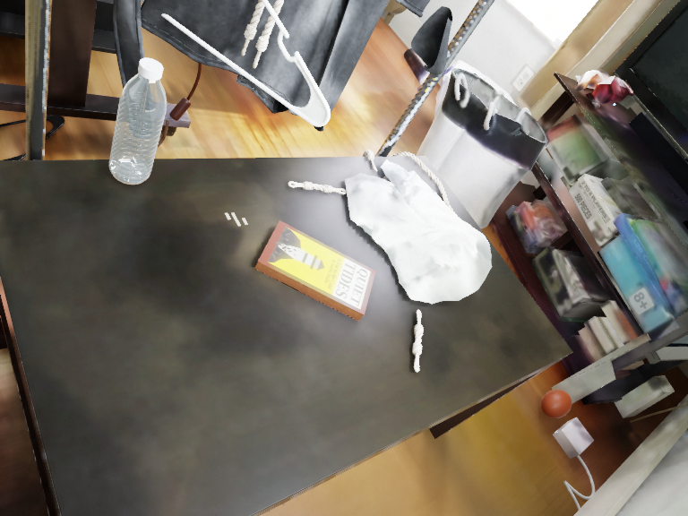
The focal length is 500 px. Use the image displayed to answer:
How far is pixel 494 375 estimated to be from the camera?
87.8 cm

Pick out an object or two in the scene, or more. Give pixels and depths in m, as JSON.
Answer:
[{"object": "hanger", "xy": [322, 113], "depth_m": 0.727}, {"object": "water bottle", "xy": [131, 143], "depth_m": 0.704}, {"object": "yellow book", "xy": [337, 276], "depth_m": 0.824}, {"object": "clothes rack", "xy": [39, 49], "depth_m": 0.608}, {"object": "white bag", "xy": [405, 228], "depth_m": 0.950}, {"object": "twisted rope", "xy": [247, 33], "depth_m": 0.755}]

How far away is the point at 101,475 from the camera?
1.717 ft

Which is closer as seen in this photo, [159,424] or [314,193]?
[159,424]

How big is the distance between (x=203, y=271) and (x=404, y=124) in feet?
1.889

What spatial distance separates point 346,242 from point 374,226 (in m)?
0.067

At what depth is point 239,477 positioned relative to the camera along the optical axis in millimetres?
584

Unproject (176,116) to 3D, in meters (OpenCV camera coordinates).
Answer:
(-0.466, -0.396, 1.392)

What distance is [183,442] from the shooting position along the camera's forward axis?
57.9 centimetres

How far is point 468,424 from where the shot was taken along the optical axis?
54.30 inches

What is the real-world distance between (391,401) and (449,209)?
0.494m

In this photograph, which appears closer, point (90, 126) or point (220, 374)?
point (220, 374)

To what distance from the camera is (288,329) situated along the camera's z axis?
2.435 feet

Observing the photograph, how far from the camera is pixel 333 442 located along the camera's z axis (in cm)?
66.4

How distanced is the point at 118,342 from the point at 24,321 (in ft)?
0.344

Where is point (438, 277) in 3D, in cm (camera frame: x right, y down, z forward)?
(16.7, 3.4, 88.2)

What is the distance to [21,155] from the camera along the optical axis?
1.251 meters

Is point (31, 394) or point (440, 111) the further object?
point (440, 111)
